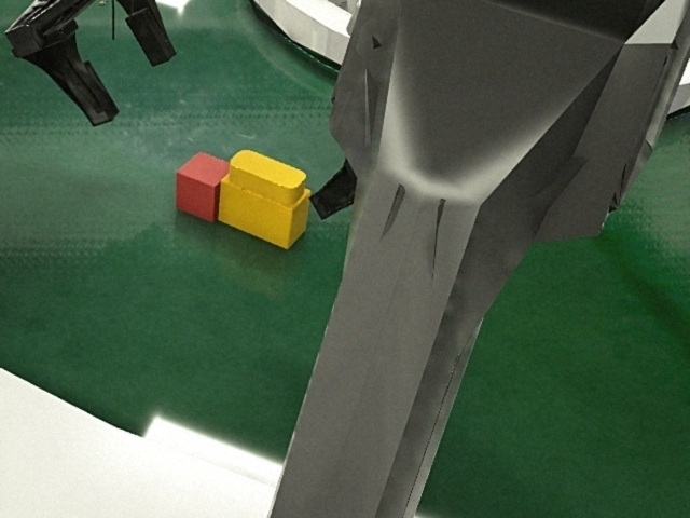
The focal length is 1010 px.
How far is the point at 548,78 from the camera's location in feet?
0.906

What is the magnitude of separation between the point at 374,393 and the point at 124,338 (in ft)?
1.428

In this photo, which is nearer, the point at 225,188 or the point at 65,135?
the point at 225,188

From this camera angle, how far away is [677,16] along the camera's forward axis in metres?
0.284

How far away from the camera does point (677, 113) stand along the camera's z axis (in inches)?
40.91

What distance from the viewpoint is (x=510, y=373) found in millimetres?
716

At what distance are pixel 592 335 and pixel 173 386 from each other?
0.315m

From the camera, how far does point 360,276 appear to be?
28.1 centimetres

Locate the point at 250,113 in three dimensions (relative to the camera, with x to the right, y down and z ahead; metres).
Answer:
(-0.087, -0.133, 0.931)

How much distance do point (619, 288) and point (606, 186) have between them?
0.541 metres

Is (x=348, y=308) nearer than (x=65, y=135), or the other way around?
(x=348, y=308)

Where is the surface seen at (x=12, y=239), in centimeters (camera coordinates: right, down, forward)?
(-24.7, -1.5, 75.3)

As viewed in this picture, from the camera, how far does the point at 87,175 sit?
825 mm

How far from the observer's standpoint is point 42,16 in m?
0.676

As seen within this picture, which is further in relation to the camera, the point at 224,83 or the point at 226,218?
the point at 224,83

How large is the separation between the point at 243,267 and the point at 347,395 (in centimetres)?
48.3

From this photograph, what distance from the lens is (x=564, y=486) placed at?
64.5 cm
